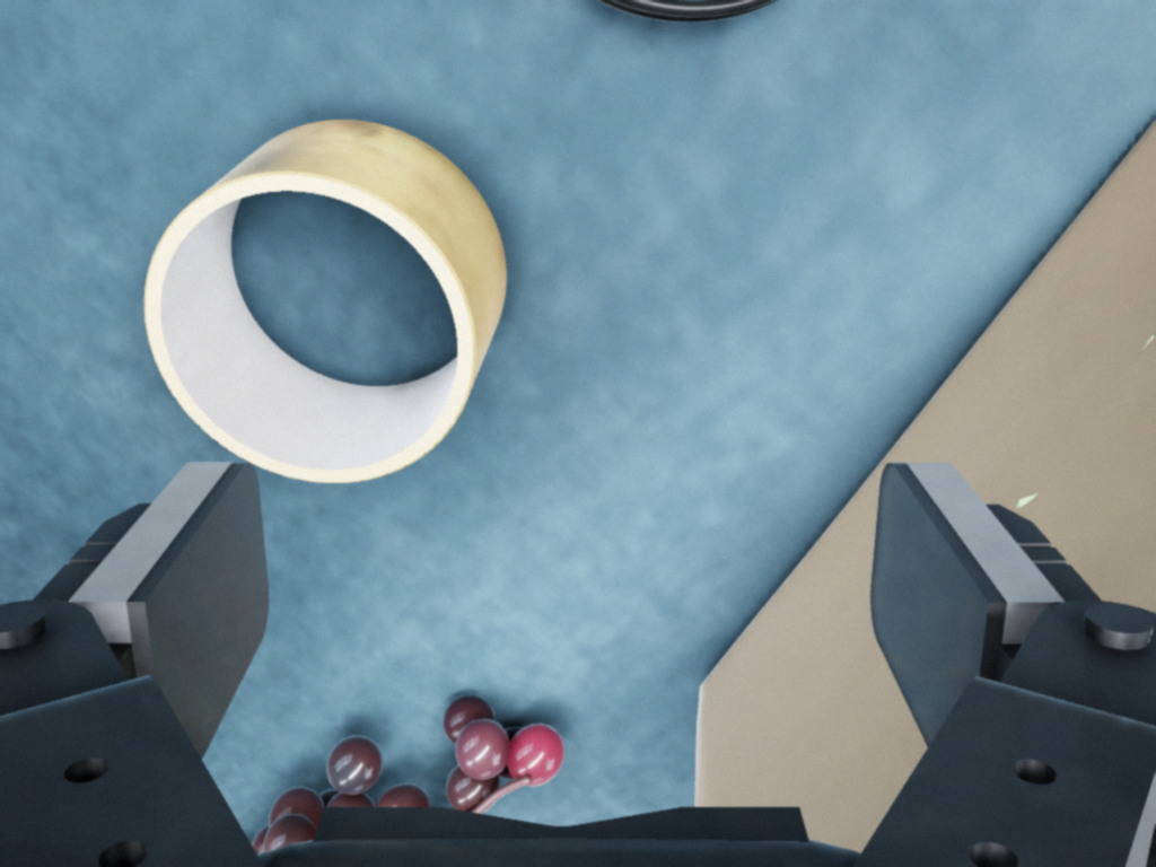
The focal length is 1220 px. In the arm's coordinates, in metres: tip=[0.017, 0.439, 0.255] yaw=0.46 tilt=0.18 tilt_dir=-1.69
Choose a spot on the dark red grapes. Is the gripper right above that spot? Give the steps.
Dark red grapes: at (491, 753)
Spot straight below the gripper: (653, 109)
Gap right in the image ≈ -0.045 m
Gap up in the image ≈ -0.208 m
Image right, in the arm's axes = (cos(yaw), sin(yaw)) = (cos(0.46), sin(0.46)) = (0.896, 0.444)
Image up, in the arm's axes = (-sin(yaw), cos(yaw)) = (-0.444, 0.896)
Move = gap right · image right + gap up · image up = -0.045 · (0.896, 0.444) + (-0.208) · (-0.444, 0.896) = (0.052, -0.206) m
Target = tip + move = (0.017, 0.439) + (0.052, -0.206) = (0.069, 0.233) m
Length of the move = √(0.052² + (-0.206)²) = 0.212 m
Lined up (within 0.02 m)? 0.212 ≥ 0.02, so no
